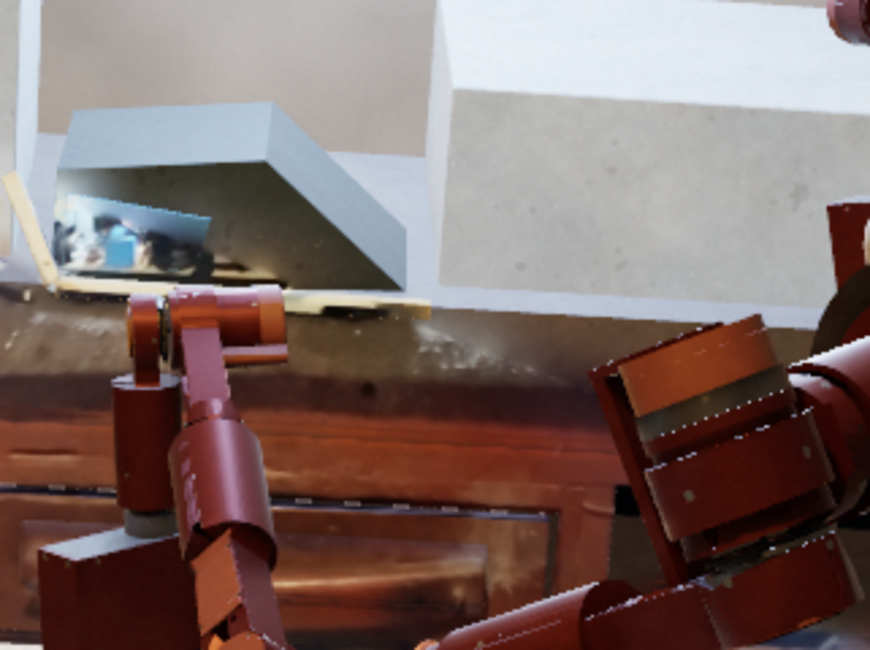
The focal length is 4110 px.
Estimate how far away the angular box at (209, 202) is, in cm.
349.6
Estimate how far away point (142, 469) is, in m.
2.743
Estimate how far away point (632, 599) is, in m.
2.355
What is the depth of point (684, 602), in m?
2.274
